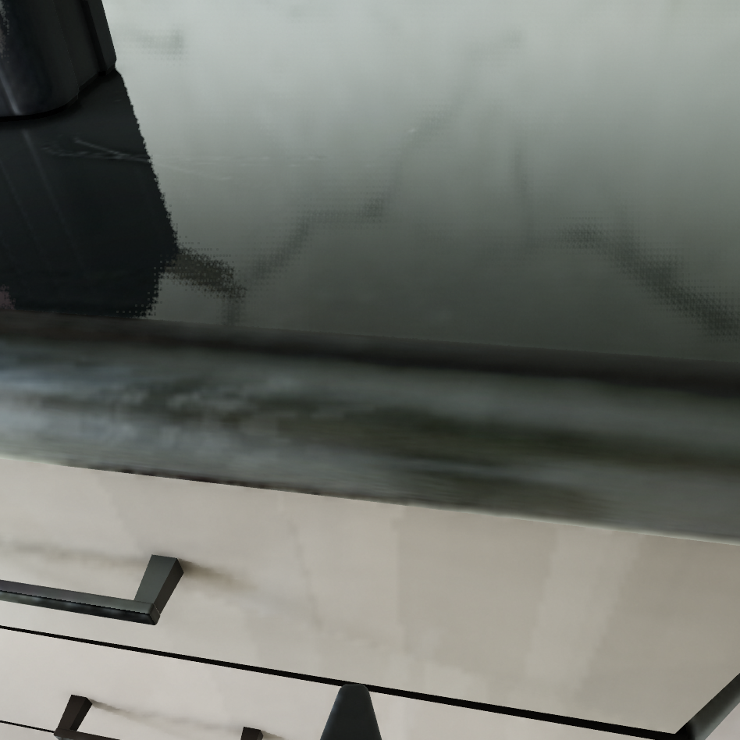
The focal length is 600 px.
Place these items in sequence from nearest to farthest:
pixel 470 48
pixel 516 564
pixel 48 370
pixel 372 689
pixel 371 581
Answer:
pixel 48 370, pixel 516 564, pixel 371 581, pixel 372 689, pixel 470 48

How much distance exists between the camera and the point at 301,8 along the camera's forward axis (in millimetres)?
464

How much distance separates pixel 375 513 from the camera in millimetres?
208

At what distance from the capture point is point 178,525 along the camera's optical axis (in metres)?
0.24

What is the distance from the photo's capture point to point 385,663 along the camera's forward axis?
29.1cm

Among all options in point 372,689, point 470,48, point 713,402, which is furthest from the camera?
point 470,48

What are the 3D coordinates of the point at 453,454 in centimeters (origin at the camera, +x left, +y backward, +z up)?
(-2.0, -14.0, -2.0)

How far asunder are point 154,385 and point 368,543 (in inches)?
4.28

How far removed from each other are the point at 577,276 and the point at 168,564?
0.656 feet

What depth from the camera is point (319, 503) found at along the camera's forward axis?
211 millimetres

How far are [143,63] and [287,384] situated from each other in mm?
308

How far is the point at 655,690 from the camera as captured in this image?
0.26 metres

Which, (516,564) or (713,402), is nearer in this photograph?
(713,402)

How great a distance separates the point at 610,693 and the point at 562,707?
0.03m

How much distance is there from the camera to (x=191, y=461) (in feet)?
0.51

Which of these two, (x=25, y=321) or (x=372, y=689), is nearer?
(x=25, y=321)

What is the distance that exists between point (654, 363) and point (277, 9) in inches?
17.70

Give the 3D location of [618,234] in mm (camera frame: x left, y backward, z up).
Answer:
(-75, -181, 41)

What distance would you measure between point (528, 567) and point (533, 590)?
0.02 meters

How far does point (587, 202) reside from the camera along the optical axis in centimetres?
19.8

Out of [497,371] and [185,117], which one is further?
[185,117]

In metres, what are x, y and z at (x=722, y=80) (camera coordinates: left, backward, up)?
(-0.169, -0.286, 0.139)

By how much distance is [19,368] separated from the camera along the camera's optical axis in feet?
0.51
